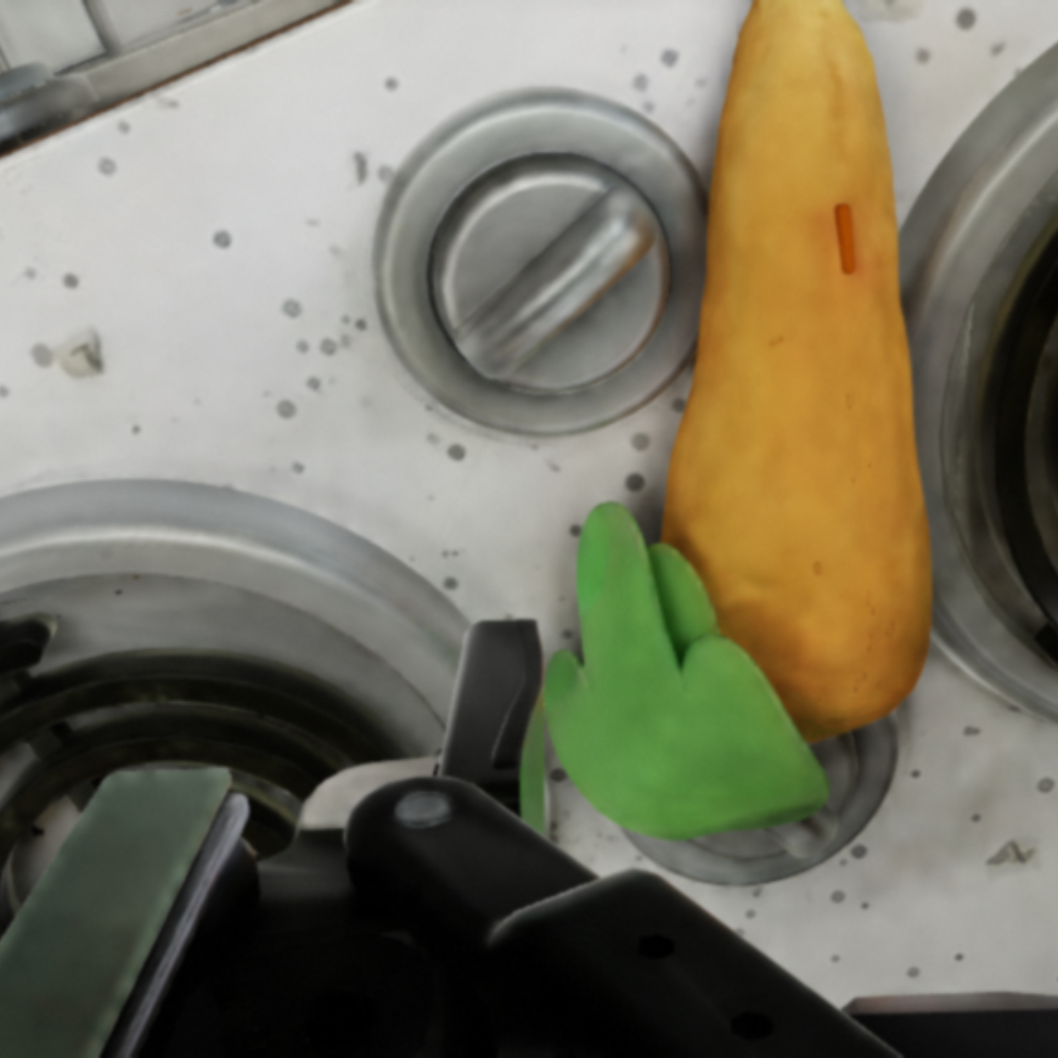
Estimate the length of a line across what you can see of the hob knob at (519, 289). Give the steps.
True span ≈ 3.5 cm
Edges: (445, 326), (657, 221)
Span in the image = sqrt((657 - 445)^2 + (326 - 221)^2) = 237 px
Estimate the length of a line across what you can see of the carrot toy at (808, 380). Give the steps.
True span ≈ 11.5 cm
Edges: (693, 837), (881, 94)
Span in the image = sqrt((881 - 693)^2 + (837 - 94)^2) = 766 px
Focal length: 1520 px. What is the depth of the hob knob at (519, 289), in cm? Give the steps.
Depth = focal length * true span / span in the image = 1520 * 3.5 / 237 = 22.4 cm
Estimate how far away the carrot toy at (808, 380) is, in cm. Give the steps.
Depth = focal length * true span / span in the image = 1520 * 11.5 / 766 = 22.8 cm
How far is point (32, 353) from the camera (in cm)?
23.2
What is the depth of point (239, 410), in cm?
23.9
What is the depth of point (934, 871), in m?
0.289
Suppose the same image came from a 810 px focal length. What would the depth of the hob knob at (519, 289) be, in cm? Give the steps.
Depth = focal length * true span / span in the image = 810 * 3.5 / 237 = 12.0 cm
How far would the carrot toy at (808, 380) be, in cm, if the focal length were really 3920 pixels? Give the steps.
Depth = focal length * true span / span in the image = 3920 * 11.5 / 766 = 58.9 cm
